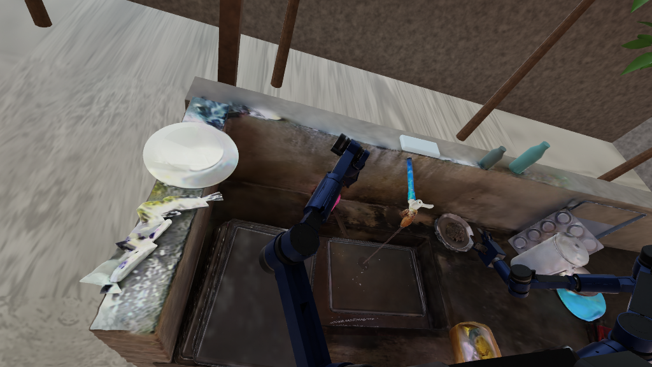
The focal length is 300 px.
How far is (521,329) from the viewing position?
132.5cm

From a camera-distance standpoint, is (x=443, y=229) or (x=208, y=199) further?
(x=443, y=229)

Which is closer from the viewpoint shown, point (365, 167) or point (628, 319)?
point (628, 319)

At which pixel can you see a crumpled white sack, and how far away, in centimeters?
(142,244), 64.0 centimeters

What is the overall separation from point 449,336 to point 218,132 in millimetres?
1165

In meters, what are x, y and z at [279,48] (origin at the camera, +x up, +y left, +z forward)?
(1.228, 0.425, 2.688)

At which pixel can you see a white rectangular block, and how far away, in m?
(426,148), 1.201 m

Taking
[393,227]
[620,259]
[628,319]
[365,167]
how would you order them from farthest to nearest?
[620,259] > [393,227] > [365,167] > [628,319]

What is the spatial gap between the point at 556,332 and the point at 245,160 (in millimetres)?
1609

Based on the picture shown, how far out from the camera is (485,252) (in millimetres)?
1237

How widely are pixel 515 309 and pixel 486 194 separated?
549mm

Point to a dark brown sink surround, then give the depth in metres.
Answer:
(433,283), 1.364 metres

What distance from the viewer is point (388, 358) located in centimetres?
108.0

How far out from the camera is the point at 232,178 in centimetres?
129.6

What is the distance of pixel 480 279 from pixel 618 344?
648mm

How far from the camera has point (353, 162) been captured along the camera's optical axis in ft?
2.926

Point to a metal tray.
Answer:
(381, 289)

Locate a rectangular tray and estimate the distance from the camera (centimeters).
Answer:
[196,316], 92.8 centimeters

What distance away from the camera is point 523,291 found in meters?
1.026

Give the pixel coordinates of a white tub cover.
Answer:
(197,162)

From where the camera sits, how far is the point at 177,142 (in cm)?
81.6

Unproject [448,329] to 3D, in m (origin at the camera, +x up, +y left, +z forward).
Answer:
(-0.601, -0.504, 1.218)

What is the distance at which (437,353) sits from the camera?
114.7cm
